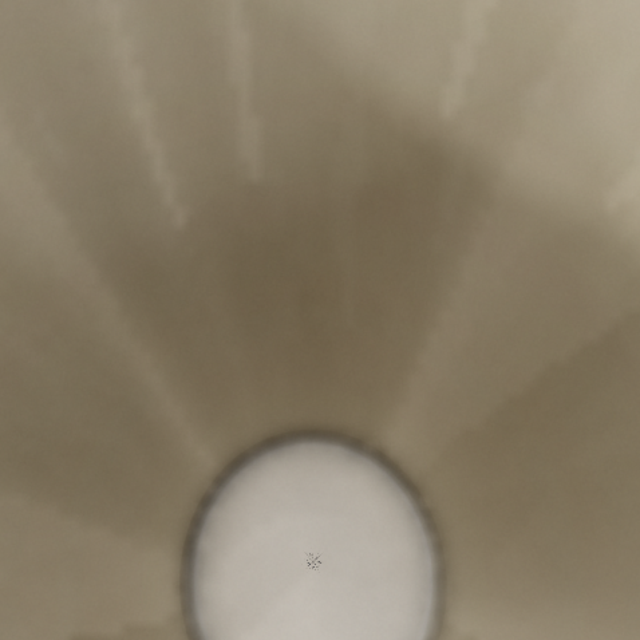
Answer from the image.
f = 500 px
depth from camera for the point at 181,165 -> 5.6 centimetres
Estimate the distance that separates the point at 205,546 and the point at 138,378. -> 6.4 centimetres
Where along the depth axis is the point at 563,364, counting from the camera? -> 6.5 centimetres
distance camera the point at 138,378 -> 7.8 centimetres
